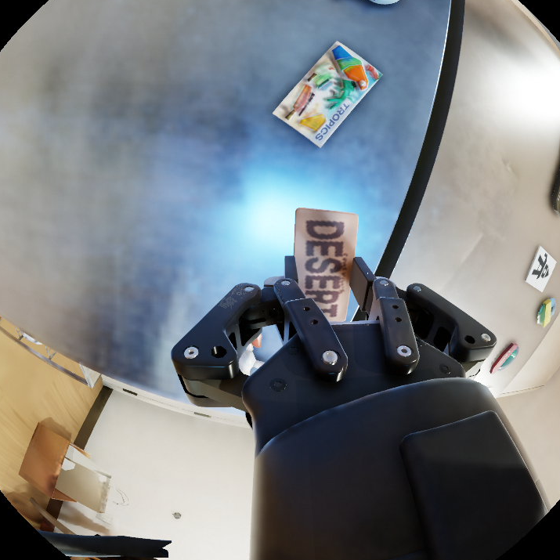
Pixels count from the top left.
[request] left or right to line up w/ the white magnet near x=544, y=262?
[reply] Right.
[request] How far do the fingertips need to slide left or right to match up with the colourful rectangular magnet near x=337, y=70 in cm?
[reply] Right by 1.6 cm.
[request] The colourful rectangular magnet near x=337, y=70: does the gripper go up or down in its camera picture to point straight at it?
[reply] Up.
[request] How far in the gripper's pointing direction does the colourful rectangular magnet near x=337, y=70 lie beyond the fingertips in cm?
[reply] 4.1 cm.
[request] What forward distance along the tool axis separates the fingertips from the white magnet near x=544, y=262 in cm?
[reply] 4.2 cm.
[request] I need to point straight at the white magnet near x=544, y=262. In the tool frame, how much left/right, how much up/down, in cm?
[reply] Right by 36.3 cm, then down by 1.2 cm.
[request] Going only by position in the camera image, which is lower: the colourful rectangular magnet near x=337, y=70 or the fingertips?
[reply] The fingertips.
